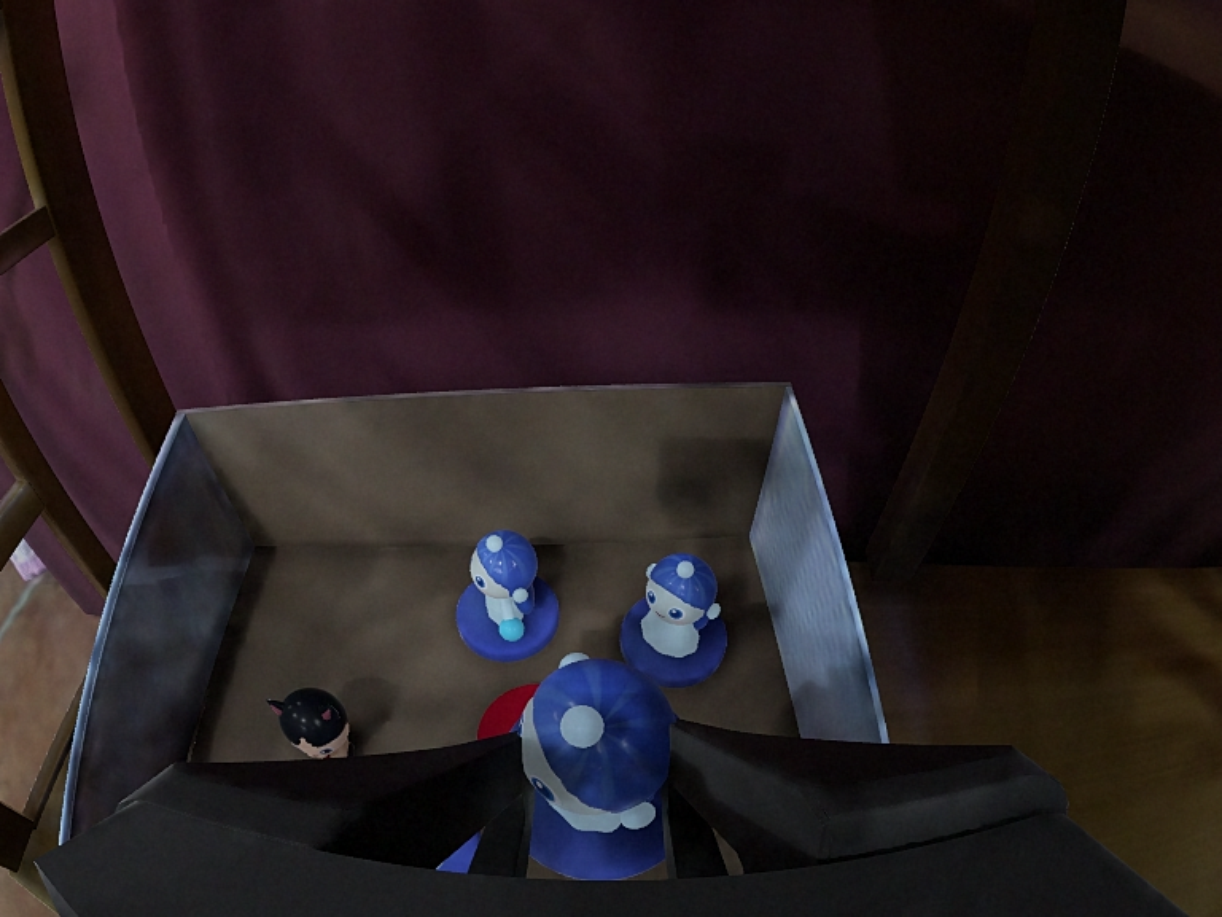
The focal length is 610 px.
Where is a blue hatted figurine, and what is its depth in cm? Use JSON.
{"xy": [503, 567], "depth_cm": 22.1}
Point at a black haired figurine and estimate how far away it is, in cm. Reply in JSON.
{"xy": [319, 733], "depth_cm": 17.8}
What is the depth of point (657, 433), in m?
0.246
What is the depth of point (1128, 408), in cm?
24.4
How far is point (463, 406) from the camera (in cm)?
23.1
